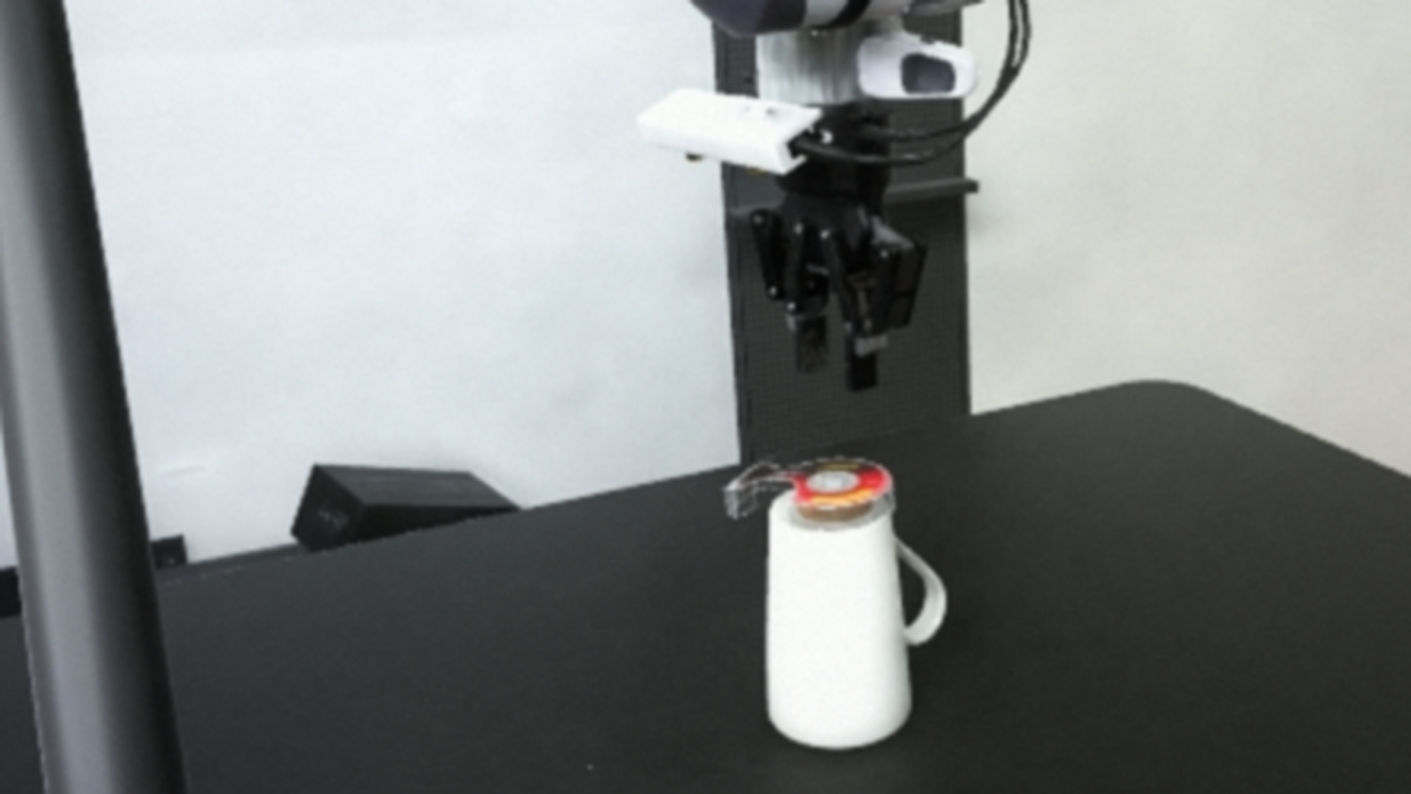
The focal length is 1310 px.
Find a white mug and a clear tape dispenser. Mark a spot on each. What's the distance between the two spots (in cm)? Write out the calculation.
White mug: pixel (811, 675), depth ≈ 72.9 cm
Clear tape dispenser: pixel (839, 485), depth ≈ 75.0 cm
Offset across the image ≈ 10.3 cm
Depth offset = 75.0 - 72.9 = 2.1 cm
Total distance = √(offset across the image² + depth offset²) = √(10.3² + 2.1²) = 10.5 cm
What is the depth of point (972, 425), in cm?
120.7
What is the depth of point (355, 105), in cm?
136.7
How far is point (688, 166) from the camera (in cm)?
150.5
